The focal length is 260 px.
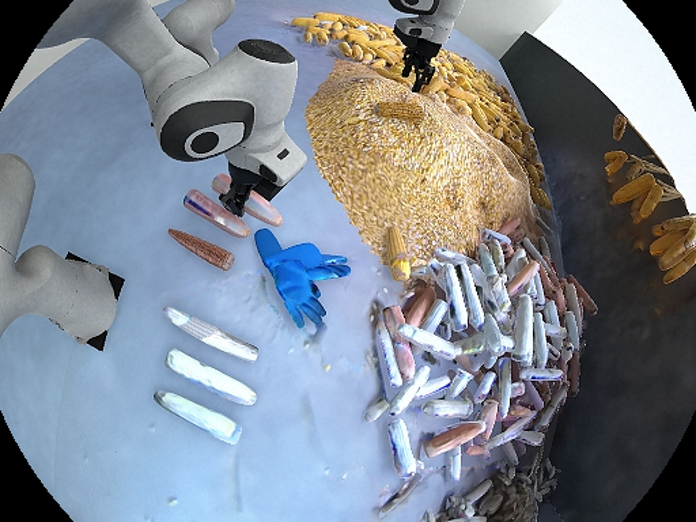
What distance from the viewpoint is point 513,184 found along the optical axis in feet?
2.968

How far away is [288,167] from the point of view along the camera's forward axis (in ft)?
1.128

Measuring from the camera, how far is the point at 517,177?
1.014 metres

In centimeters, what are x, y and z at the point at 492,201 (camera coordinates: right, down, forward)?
(55.0, -22.5, 86.9)

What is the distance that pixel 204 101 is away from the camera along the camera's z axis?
0.197 meters

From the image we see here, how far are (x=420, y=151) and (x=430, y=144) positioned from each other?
4.6 centimetres

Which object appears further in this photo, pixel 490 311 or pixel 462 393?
pixel 490 311

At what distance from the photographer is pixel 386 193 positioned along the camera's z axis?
0.712 metres

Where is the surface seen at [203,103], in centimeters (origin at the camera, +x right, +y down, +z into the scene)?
(-14.2, -15.4, 19.6)

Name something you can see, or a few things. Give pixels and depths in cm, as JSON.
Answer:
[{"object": "bare cob", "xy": [540, 332], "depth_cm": 57.4}, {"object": "loose white cob", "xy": [219, 381], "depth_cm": 41.1}]

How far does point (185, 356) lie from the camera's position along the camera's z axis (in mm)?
408

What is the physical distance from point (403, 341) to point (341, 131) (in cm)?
61.4

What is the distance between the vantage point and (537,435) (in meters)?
0.525

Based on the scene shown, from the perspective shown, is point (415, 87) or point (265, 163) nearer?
point (265, 163)

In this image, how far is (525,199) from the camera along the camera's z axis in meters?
0.967

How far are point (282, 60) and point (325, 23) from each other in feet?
4.749

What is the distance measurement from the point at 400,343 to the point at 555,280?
73.0cm

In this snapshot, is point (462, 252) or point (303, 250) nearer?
point (303, 250)
